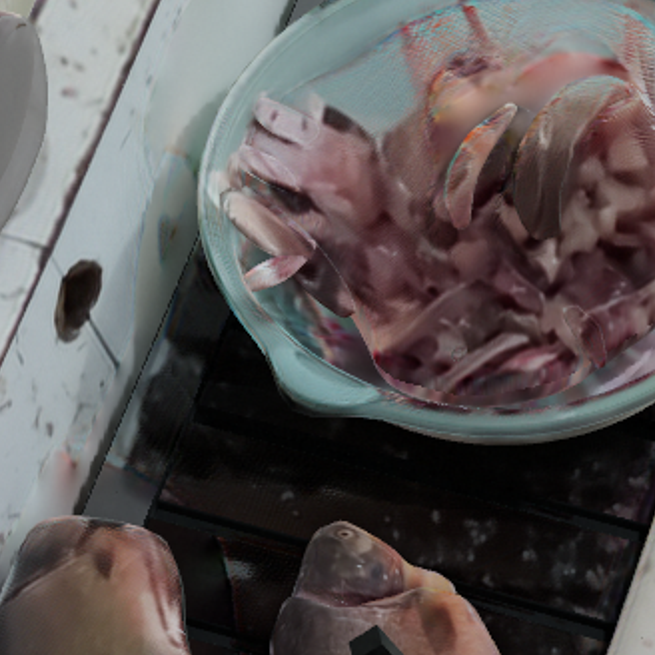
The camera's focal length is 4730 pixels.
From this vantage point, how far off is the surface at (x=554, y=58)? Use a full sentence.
The surface at (x=554, y=58) has a depth from the camera of 12.0 ft.
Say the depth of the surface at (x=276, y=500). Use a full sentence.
The image puts the surface at (x=276, y=500) at a depth of 11.9 ft.
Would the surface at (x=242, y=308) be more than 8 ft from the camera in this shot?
yes
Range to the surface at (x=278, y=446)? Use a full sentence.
From the viewpoint of this photo, the surface at (x=278, y=446) is 12.0 ft away.
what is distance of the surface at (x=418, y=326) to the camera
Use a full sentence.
Measured from the camera, the surface at (x=418, y=326) is 11.7 ft away.
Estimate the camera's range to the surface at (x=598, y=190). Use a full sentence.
Relative to the camera, the surface at (x=598, y=190) sits at a depth of 11.7 ft.
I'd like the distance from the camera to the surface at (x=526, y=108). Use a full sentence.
The surface at (x=526, y=108) has a depth from the camera of 11.9 ft.
